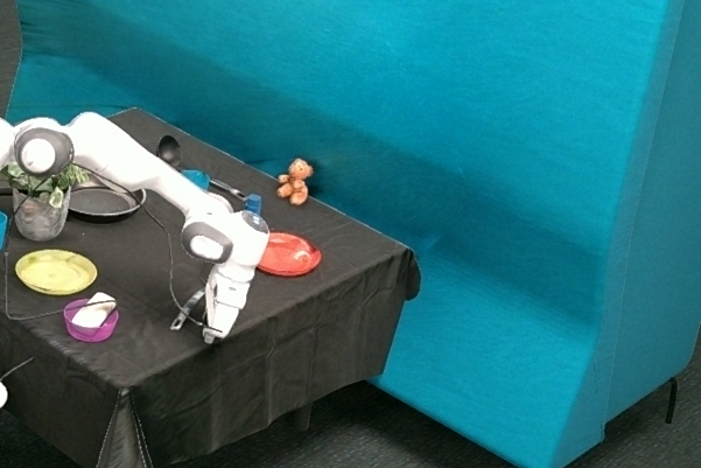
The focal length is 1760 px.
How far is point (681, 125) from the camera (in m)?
4.024
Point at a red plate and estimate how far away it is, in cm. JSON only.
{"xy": [294, 249], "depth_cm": 425.8}
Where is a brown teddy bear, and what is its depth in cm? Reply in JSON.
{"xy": [295, 189], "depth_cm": 449.0}
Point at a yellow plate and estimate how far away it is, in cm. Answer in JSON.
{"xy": [53, 270], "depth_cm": 403.2}
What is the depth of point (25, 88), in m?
5.156
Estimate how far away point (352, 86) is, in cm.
425.0
